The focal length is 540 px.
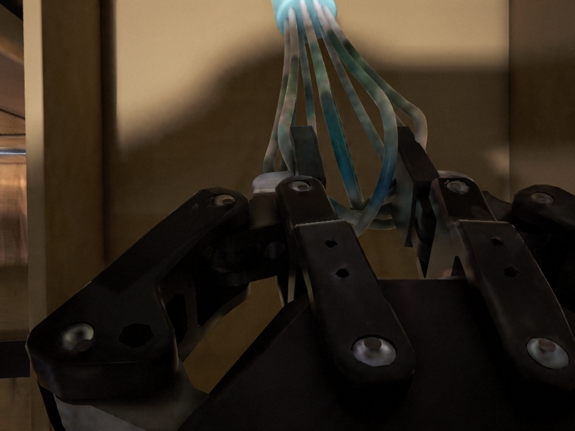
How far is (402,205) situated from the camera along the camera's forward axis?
0.496 ft

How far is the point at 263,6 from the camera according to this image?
0.299 metres

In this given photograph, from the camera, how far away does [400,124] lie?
18.1 centimetres

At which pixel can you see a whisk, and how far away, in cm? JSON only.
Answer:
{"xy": [292, 24], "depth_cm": 20.1}

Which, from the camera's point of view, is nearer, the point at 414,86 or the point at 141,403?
the point at 141,403

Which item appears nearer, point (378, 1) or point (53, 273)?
point (53, 273)

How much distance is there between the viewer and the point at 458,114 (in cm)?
30.6

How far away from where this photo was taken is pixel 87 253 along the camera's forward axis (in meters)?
0.267

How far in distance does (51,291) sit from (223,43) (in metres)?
0.162

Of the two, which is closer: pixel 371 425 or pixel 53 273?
pixel 371 425

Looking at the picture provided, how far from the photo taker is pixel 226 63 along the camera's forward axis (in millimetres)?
299

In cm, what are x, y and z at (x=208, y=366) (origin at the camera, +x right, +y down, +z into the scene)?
(-4.4, 8.5, 30.2)

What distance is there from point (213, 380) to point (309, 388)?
23.6cm

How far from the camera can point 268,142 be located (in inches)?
11.85

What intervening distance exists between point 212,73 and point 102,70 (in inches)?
2.42

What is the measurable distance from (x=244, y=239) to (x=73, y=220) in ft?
0.510

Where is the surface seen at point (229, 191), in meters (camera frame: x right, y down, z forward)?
(-0.014, -0.006, 0.126)

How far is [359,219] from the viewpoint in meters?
0.158
